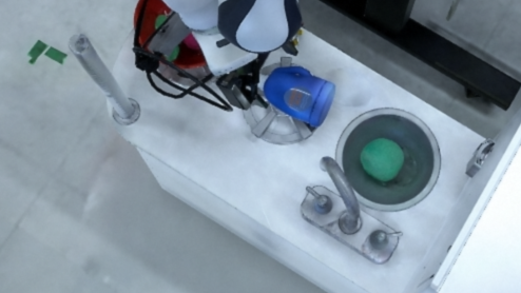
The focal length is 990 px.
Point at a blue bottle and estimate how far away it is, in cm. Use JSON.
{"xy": [311, 104], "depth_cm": 149.0}
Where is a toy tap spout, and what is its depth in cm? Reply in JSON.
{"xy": [327, 165], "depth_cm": 138.2}
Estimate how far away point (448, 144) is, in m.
1.560
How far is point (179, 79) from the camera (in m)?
1.557
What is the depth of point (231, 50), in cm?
126.8
